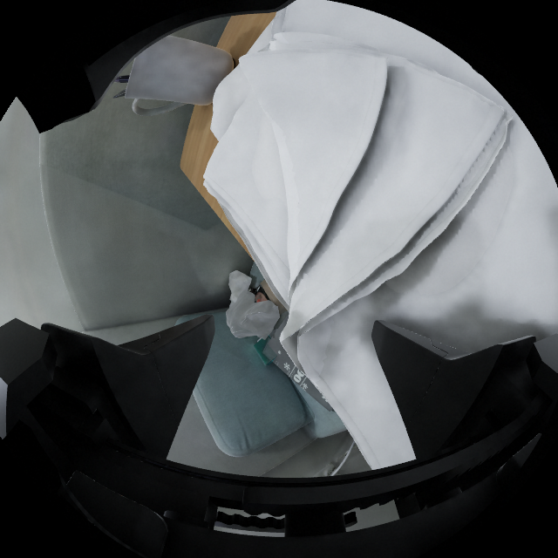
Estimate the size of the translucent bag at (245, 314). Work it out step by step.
Actual span ≈ 13.8 cm
Edge pixels: (230, 306), (272, 329)
Span in the image = sqrt((272 - 230)^2 + (329 - 306)^2) = 48 px
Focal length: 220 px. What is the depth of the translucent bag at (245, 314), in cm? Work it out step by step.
Depth = focal length * actual span / span in the image = 220 * 13.8 / 48 = 63.2 cm
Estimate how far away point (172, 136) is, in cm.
36.7
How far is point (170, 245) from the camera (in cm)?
56.9
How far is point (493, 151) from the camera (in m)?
0.05
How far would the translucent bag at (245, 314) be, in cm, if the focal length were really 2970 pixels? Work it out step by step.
Depth = focal length * actual span / span in the image = 2970 * 13.8 / 48 = 853.9 cm
